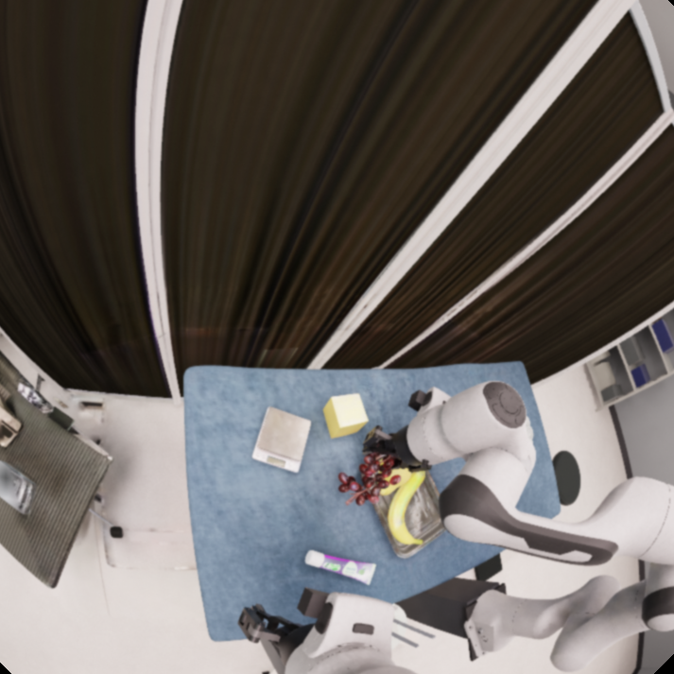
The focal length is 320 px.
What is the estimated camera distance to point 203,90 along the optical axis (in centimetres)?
28.3

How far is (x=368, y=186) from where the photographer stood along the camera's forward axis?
1.652 ft

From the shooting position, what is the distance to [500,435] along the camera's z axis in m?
0.355

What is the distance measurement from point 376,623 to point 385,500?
1.693 feet

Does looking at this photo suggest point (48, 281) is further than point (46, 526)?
No

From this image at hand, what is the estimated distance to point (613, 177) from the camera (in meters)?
0.591

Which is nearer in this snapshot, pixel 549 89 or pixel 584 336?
pixel 549 89

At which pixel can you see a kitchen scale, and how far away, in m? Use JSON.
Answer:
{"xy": [289, 431], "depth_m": 0.682}

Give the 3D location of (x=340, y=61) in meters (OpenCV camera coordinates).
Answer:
(0.006, -0.333, 0.294)

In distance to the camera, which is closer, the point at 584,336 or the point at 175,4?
the point at 175,4

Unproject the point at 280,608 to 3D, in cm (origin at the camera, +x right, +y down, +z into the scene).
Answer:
(-11.4, 56.0, 49.8)

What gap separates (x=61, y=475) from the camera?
61.9 centimetres

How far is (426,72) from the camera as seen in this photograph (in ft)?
1.049

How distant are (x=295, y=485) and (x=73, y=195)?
0.683m

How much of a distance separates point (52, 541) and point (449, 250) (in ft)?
4.383

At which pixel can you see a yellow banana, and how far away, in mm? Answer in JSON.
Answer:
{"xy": [400, 505], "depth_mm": 673}

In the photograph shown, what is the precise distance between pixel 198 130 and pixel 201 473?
606 millimetres

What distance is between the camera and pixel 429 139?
431mm

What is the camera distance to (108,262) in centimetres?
47.4

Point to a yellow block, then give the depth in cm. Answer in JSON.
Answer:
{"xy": [345, 413], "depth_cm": 70.2}

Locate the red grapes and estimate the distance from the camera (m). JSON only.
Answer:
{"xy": [347, 483], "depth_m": 0.581}
